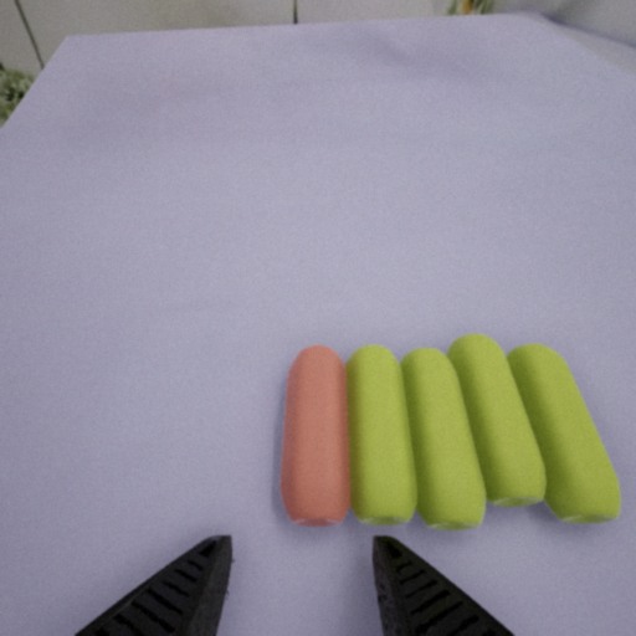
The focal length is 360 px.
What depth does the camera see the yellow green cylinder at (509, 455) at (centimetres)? The distance from the camera to the yellow green cylinder at (509, 455) comes out to 9.5 cm.
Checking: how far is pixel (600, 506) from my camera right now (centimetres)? Pixel (600, 506) lies at roughly 9.0 cm from the camera.
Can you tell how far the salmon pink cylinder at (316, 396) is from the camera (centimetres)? Along the camera's viewing axis, the salmon pink cylinder at (316, 396) is 10.6 cm out.
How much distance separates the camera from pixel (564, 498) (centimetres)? The depth of pixel (564, 498) is 9.3 cm.
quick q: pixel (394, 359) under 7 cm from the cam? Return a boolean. False
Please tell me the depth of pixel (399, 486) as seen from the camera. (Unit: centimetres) From the lens, pixel (399, 486) is about 9.1 cm away.
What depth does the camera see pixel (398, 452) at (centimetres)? In this image, the depth of pixel (398, 452) is roughly 9.6 cm.
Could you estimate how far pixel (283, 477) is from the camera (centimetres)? Pixel (283, 477) sits 9.7 cm from the camera.
